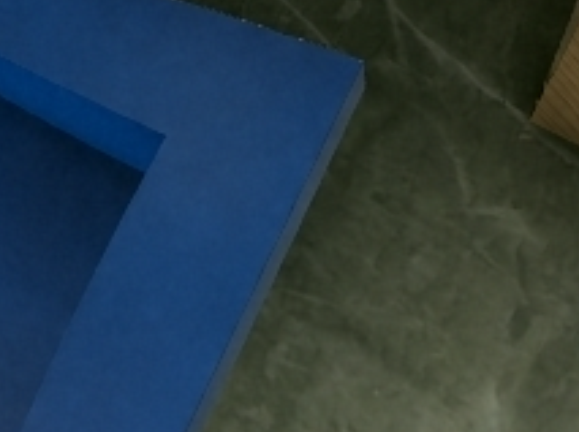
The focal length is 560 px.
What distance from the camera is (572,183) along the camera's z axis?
12.7 cm

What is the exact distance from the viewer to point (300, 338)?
130 millimetres

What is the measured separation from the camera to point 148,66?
0.084 metres

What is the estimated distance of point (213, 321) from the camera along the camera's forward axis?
72 mm

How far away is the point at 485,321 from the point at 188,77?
86 mm

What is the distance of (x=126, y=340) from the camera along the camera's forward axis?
7.3 centimetres

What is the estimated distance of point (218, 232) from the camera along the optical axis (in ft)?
0.246

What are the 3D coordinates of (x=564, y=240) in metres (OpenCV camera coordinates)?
(0.066, 0.008, 0.124)

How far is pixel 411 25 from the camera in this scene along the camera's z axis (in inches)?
5.70

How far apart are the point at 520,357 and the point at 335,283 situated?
47mm

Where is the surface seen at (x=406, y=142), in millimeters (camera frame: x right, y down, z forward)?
(29, -18, 137)

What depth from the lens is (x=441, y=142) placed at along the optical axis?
0.444 ft

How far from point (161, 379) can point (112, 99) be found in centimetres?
4.3

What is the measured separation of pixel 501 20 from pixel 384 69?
0.037m

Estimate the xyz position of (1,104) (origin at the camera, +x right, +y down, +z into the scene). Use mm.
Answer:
(-91, -31, 156)

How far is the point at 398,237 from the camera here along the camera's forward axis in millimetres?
131
